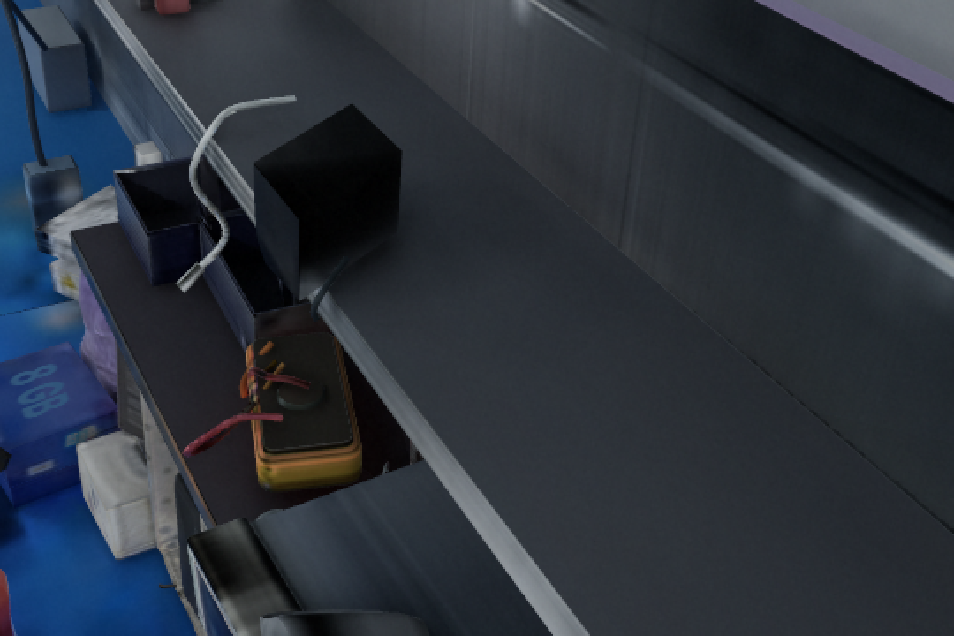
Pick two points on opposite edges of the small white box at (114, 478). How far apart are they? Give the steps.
Physical size ≈ 16.9 cm
Endpoints: (107, 434), (128, 558)
Apparent size = √((128 - 107)² + (558 - 434)²) = 126 px
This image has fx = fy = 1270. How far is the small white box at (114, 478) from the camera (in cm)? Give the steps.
Depth = focal length · physical size / apparent size = 1270 · 16.9 / 126 = 170.3 cm
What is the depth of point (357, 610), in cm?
84.0
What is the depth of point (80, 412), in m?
1.722
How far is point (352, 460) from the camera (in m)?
1.053
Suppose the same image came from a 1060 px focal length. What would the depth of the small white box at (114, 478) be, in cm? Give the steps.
Depth = focal length · physical size / apparent size = 1060 · 16.9 / 126 = 142.2 cm
